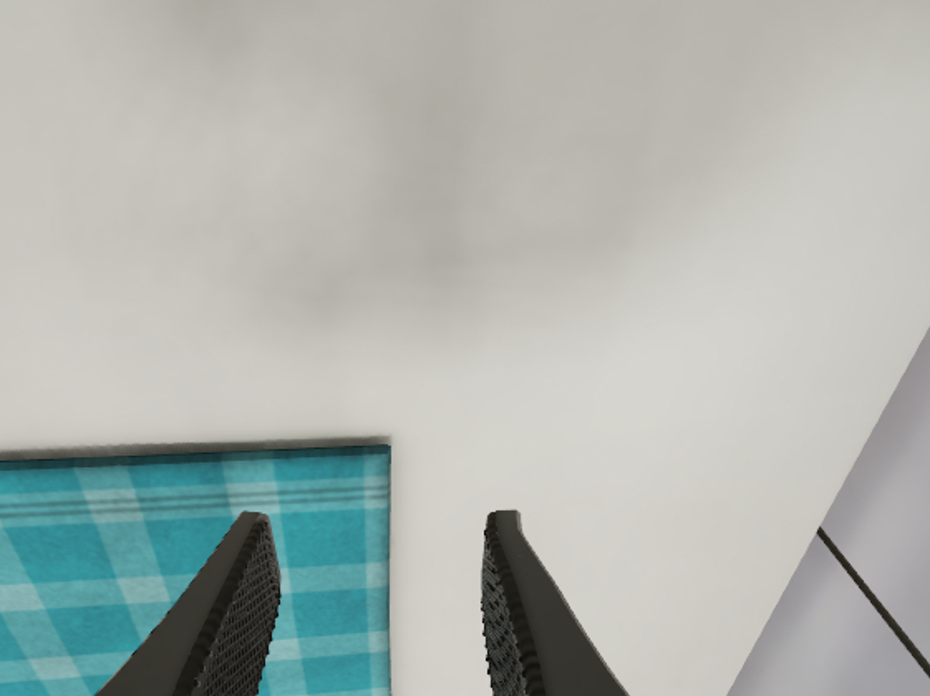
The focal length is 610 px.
* **fingertip approach distance the spot at pixel (489, 441):** 5.8 cm
* **fingertip-to-spot at pixel (929, 675) lateral offset:** right by 18.1 cm
* **the spot at pixel (489, 441) left-right relation to gripper:** right
